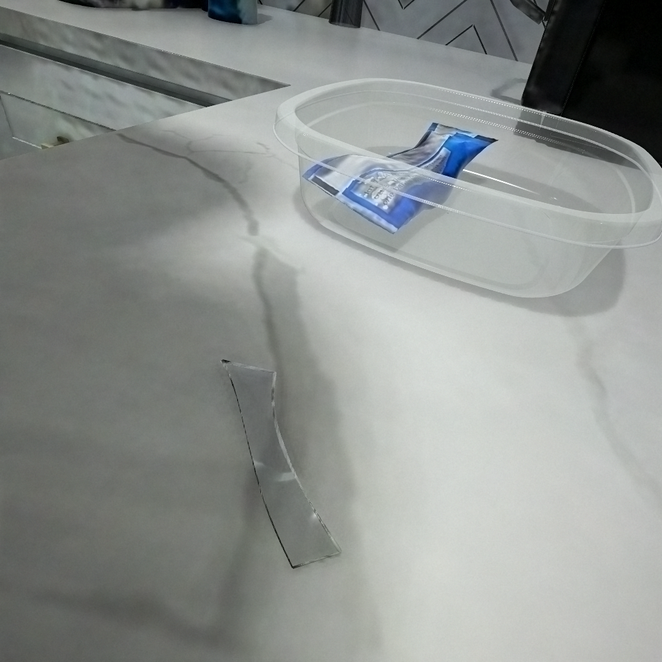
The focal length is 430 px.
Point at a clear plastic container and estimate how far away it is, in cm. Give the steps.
Pixel: (478, 221)
Endpoints: (274, 134), (659, 239)
Span in pixels = sqrt((659 - 274)^2 + (239 - 134)^2) = 399 px
True span ≈ 14.4 cm
Depth = focal length * true span / span in pixels = 430 * 14.4 / 399 = 15.5 cm
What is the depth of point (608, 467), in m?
0.12
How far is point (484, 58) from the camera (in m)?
0.81
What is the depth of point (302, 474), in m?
0.11
